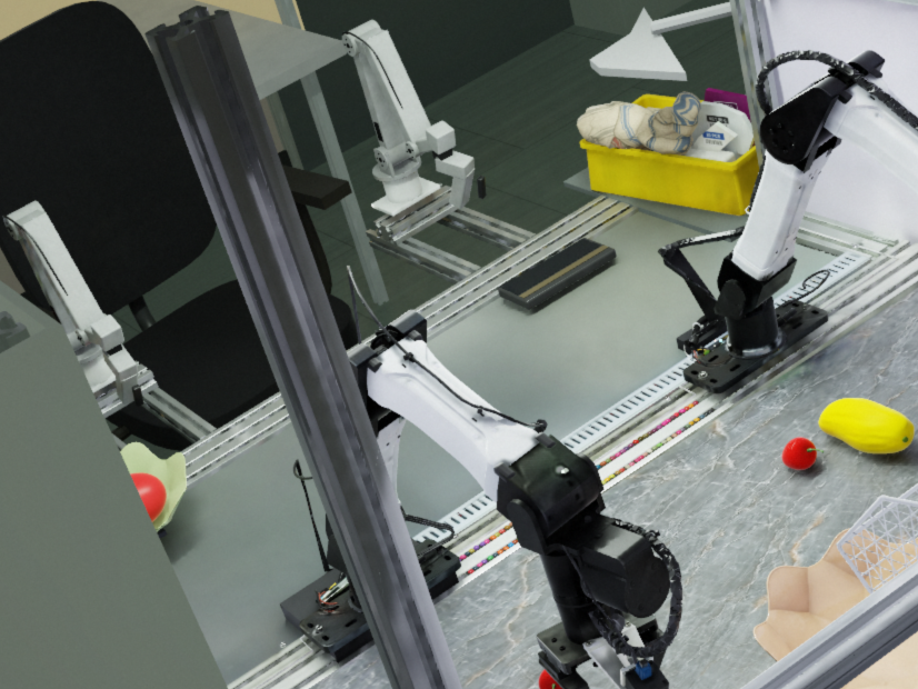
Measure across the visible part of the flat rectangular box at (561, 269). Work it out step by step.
Physical size ≈ 17.2 cm
Endpoints: (510, 301), (604, 244)
Apparent size = √((604 − 510)² + (301 − 244)²) = 110 px
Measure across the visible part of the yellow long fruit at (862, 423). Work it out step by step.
Physical size ≈ 11.3 cm
Endpoints: (825, 408), (910, 444)
Apparent size = √((910 − 825)² + (444 − 408)²) = 92 px
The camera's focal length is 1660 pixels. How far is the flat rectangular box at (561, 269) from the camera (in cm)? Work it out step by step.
Distance = focal length × physical size / apparent size = 1660 × 17.2 / 110 = 259.6 cm
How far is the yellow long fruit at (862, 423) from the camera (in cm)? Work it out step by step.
Distance = focal length × physical size / apparent size = 1660 × 11.3 / 92 = 203.9 cm
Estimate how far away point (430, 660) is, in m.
0.95
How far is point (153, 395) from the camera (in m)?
2.60
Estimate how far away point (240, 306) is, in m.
3.37
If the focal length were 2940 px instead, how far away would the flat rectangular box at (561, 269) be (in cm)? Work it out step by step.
Distance = focal length × physical size / apparent size = 2940 × 17.2 / 110 = 459.7 cm
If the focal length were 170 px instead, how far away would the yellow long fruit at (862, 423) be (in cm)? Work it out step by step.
Distance = focal length × physical size / apparent size = 170 × 11.3 / 92 = 20.9 cm
